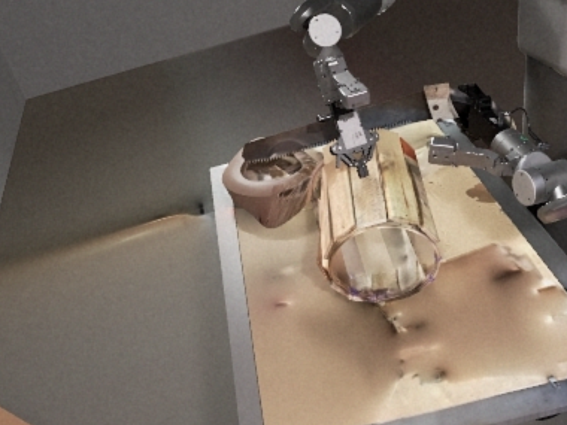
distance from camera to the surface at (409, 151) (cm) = 120.8
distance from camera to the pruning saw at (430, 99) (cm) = 109.5
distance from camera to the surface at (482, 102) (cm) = 104.5
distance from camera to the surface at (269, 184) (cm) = 137.0
